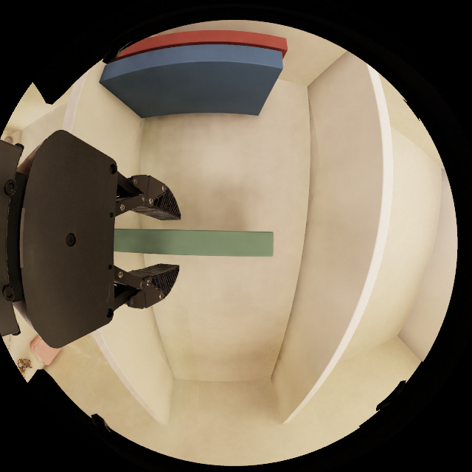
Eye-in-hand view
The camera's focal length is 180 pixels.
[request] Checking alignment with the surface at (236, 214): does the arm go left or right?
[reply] Right.
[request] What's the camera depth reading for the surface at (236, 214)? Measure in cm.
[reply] 34.1cm, roughly.
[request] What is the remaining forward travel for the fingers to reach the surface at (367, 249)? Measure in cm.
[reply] I'd say 0.8cm.
